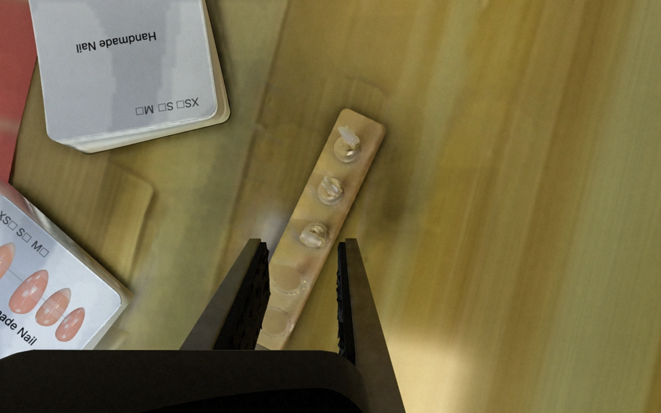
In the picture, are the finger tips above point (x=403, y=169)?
no

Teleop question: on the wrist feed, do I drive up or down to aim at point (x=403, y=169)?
up

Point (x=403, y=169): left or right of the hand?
right

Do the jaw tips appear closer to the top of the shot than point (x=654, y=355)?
yes

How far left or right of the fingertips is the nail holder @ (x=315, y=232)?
right 0.3 cm

